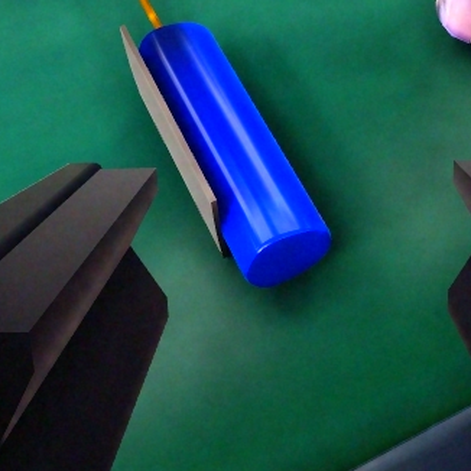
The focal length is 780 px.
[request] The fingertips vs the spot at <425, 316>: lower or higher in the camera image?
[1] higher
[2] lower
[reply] [1] higher
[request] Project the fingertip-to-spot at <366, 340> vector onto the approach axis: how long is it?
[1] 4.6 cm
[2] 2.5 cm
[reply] [1] 4.6 cm
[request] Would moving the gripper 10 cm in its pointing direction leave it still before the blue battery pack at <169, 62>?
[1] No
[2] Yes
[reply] [1] No
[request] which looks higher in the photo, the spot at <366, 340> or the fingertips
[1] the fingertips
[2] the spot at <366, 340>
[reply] [1] the fingertips
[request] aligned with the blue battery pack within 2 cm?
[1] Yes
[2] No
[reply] [2] No
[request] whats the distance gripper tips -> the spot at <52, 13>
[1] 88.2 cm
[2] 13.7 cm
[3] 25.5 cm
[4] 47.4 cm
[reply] [2] 13.7 cm
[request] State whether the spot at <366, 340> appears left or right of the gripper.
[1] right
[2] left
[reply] [1] right
